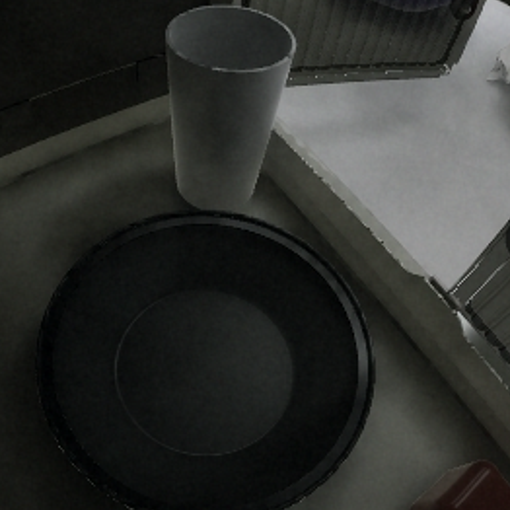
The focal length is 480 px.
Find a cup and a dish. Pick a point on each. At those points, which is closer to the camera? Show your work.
Cup: at (230, 57), depth ≈ 27.0 cm
Dish: at (156, 411), depth ≈ 22.1 cm
Comparison: 22.1 < 27.0
Closer to the camera: dish
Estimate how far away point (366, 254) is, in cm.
26.2
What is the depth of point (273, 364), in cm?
24.2
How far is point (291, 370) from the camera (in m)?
0.241
